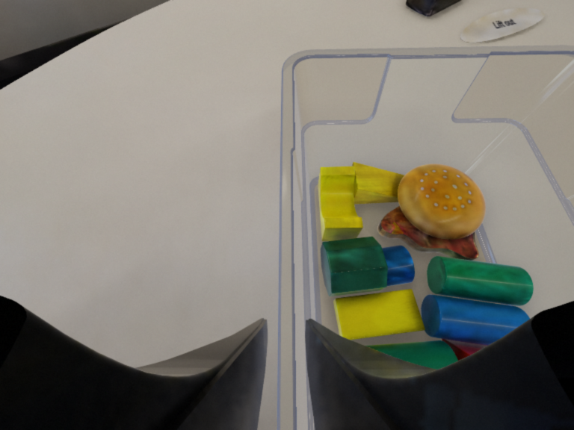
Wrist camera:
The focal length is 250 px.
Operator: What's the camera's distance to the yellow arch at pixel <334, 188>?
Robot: Roughly 22.7 cm
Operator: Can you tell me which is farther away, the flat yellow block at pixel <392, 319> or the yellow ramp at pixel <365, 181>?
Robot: The yellow ramp
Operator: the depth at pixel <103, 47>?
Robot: Roughly 36.6 cm
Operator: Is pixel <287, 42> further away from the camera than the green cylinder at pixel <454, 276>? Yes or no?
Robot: Yes
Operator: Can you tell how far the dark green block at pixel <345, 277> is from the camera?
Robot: Roughly 17.5 cm
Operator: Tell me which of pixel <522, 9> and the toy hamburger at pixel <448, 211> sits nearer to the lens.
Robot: The toy hamburger at pixel <448, 211>
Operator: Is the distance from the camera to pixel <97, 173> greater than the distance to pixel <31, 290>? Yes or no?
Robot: Yes
